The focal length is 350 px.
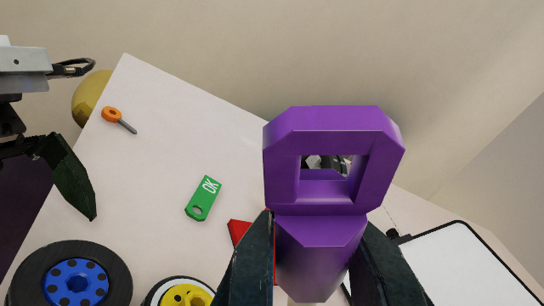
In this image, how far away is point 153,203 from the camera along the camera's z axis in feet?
1.221

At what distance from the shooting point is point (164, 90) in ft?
1.934

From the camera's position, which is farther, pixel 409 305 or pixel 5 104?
pixel 5 104

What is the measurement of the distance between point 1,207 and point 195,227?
1.081 metres

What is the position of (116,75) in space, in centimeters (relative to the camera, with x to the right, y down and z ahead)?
(-24.2, -12.1, 53.8)

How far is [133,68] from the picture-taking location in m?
0.589

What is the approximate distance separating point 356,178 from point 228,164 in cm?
46.3

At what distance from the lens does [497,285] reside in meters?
0.415

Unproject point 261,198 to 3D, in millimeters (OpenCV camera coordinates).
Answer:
(-15, 66, 499)

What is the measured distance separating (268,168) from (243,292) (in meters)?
0.025

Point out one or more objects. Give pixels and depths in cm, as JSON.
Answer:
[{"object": "tyre", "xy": [29, 271], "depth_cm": 21.5}, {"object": "blue hub", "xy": [73, 281], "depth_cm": 23.4}, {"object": "green tag", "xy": [206, 195], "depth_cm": 42.6}, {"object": "ring pin", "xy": [113, 115], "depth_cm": 43.9}, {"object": "purple looped handle", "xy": [312, 271], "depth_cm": 8.1}]

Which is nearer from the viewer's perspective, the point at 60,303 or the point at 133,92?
the point at 60,303

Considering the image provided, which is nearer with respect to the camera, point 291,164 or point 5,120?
point 291,164

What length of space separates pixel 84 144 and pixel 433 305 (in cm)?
39.6

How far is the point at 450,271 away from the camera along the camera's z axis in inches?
17.07

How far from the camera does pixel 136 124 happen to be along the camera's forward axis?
467 millimetres

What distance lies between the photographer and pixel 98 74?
44.41 inches

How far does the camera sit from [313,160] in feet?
1.075
